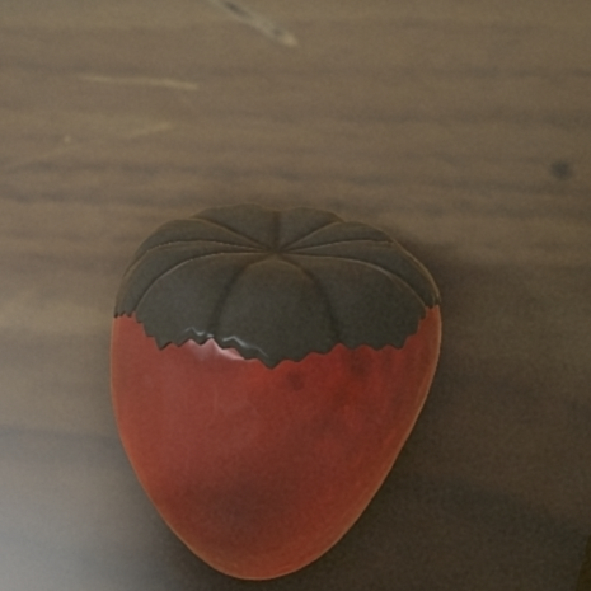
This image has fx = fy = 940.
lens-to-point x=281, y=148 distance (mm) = 145
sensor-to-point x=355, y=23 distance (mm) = 149
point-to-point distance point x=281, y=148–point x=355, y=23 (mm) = 24
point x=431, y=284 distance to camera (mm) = 112
